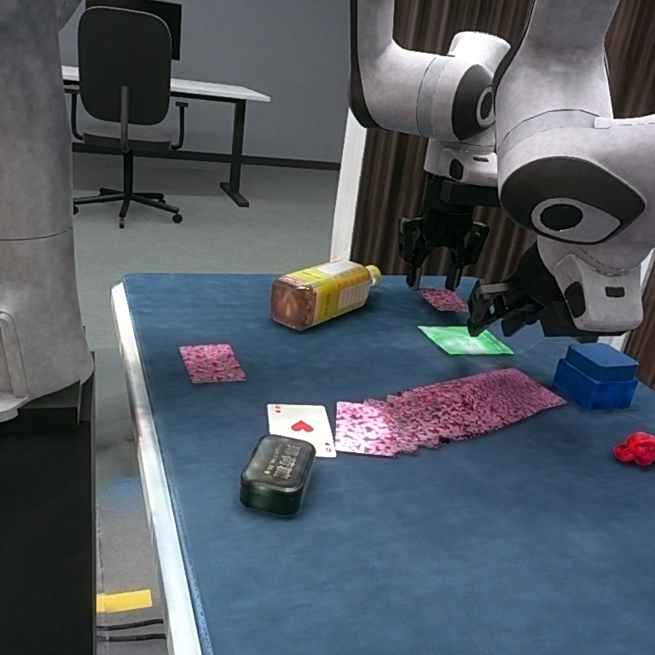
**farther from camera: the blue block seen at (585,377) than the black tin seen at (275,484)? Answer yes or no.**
Yes.

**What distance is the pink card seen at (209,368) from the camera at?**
69 centimetres from the camera.

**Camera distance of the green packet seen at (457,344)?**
83 centimetres, roughly.

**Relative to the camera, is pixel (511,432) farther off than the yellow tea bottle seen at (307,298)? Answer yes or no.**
No.

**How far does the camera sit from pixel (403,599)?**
Estimated at 43 centimetres.

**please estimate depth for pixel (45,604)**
Looks like 64 centimetres.

